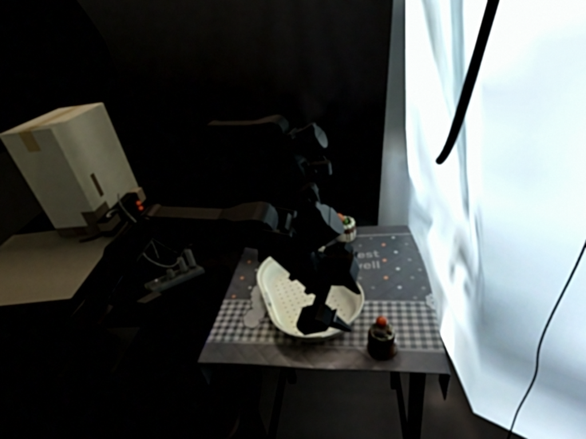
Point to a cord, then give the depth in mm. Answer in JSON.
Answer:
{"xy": [527, 392], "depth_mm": 563}

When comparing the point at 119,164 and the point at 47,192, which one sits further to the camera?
the point at 119,164

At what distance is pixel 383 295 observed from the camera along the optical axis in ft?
2.79

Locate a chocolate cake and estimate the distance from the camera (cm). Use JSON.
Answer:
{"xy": [379, 350], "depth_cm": 69.6}

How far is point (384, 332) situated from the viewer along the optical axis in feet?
2.27

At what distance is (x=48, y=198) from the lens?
128.7cm

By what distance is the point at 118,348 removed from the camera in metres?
0.83

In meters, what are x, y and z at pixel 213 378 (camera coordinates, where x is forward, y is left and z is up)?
(1.313, 0.294, -0.589)

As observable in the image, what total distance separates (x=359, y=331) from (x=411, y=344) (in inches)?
4.31

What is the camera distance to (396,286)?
870mm

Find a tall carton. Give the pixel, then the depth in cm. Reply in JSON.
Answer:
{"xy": [71, 155], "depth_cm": 121.0}

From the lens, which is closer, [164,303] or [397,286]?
[397,286]

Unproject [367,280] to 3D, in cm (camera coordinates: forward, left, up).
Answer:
(90.3, -19.0, -15.5)

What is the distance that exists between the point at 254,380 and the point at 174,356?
33.8cm

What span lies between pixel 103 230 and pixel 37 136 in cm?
37.4

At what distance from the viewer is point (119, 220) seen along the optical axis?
1.36 meters

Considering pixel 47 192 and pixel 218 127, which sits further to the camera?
pixel 47 192

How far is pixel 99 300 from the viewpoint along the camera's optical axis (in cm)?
70.9

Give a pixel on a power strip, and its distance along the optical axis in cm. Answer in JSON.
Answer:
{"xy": [183, 274], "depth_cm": 147.7}

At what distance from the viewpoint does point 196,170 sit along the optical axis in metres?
1.07

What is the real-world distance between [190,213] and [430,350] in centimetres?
53.6
